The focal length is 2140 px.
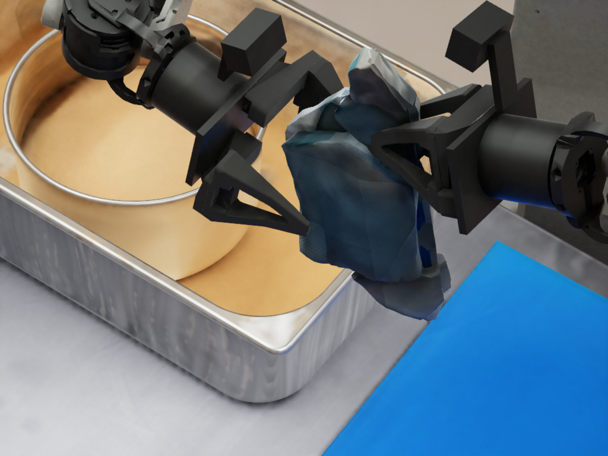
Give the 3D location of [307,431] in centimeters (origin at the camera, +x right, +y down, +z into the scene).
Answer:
(0.3, 17.4, 182.6)

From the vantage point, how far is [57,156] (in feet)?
6.323

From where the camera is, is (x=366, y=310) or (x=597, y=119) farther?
(x=597, y=119)

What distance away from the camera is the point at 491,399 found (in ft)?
5.734

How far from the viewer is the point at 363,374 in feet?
6.116

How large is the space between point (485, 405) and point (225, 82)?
38.2 centimetres

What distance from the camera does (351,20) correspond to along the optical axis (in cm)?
329.0

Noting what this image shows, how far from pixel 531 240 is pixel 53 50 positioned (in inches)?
18.49

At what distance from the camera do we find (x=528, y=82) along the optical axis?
1.448m

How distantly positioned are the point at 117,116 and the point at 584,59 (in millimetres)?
434

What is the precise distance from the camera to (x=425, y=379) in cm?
175.8

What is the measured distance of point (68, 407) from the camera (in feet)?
6.019

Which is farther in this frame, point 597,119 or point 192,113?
point 597,119

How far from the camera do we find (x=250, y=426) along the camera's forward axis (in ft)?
5.995

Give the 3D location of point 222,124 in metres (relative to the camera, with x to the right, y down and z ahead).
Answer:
(-0.058, -0.074, 1.533)

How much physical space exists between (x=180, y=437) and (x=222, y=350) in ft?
0.328
